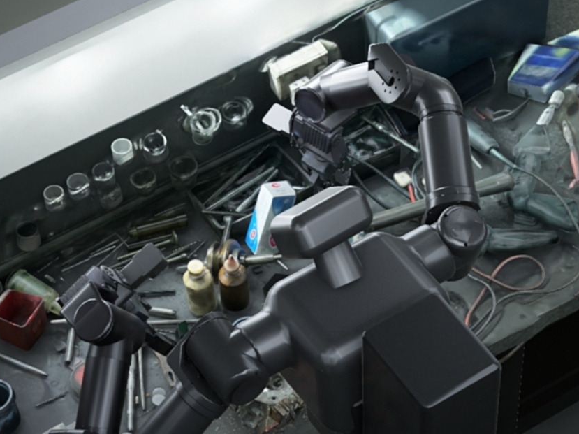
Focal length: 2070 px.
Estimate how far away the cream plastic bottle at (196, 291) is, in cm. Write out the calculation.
Physical span ≈ 5.5 cm
Edge pixels: (186, 294), (214, 288)
Span in pixels = √((214 − 186)² + (294 − 288)²) = 29 px
Distance from the camera = focal length × physical span ÷ span in pixels = 2070 × 5.5 ÷ 29 = 392.6 cm
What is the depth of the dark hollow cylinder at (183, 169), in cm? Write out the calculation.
Physical span ≈ 7.1 cm
Edge pixels: (183, 155), (183, 191)
Span in pixels = 191 − 155 = 36 px
Distance from the camera = focal length × physical span ÷ span in pixels = 2070 × 7.1 ÷ 36 = 408.2 cm
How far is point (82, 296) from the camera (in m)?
3.502
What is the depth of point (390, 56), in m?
3.623
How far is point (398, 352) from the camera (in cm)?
317.3
